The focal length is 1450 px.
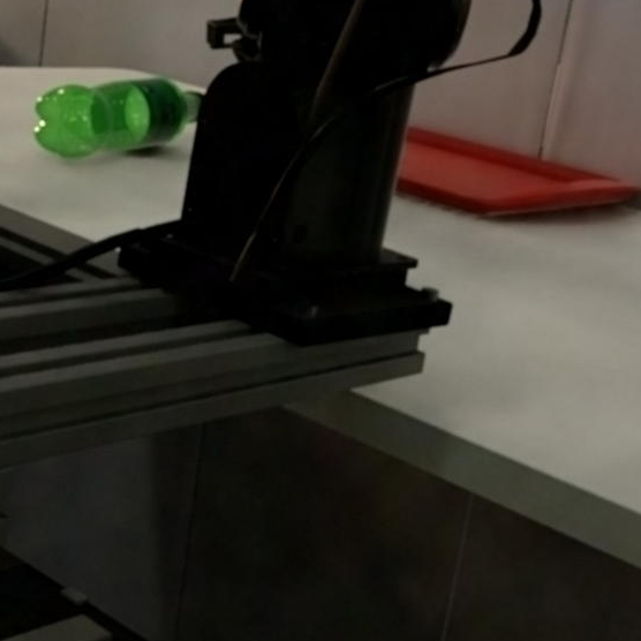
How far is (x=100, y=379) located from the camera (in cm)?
53.0

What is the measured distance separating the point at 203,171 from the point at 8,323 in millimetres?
116

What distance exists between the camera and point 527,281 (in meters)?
1.027

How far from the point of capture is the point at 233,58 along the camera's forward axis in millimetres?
1728

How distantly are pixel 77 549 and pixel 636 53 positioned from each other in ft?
3.487

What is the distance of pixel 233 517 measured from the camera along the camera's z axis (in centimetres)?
181.2

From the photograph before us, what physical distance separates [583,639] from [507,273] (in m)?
0.588

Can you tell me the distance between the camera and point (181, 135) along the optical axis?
1409 mm

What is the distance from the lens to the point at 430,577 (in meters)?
1.615

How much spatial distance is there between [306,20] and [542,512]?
0.247 m

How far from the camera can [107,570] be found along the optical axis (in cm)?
198.2

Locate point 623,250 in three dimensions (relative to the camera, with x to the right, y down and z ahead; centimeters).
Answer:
(24.0, -5.6, 117.9)

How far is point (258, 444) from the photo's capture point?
5.805ft

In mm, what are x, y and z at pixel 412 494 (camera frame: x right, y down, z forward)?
(100, 191, 1620)
